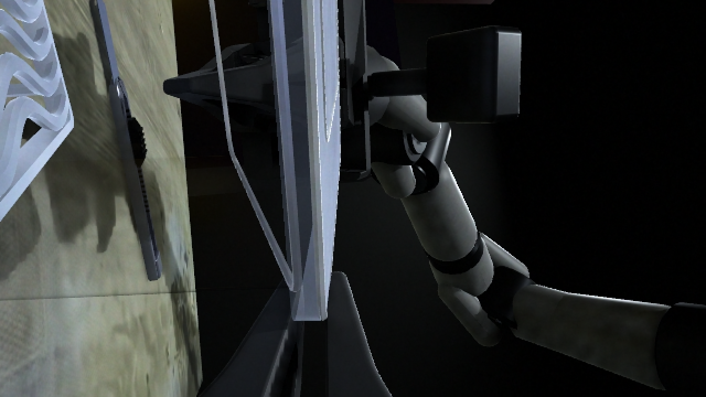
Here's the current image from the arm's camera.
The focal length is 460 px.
The depth at the translucent plastic lid at 293,74 is 65mm.
Of point 490,313 and point 606,364, the lower depth value goes to point 606,364.
Along the camera's viewing axis, point 514,277 is 549mm out.
For point 345,150 versus point 452,216, the deeper object is point 452,216.
Point 444,212 has a depth from the camera of 430mm.
A string stretched from point 452,216 to the translucent plastic lid at 293,74 would measure 390mm.
The camera's distance to point 441,146 comes out to 382mm.
Point 514,277 and point 441,146 are 248mm apart.
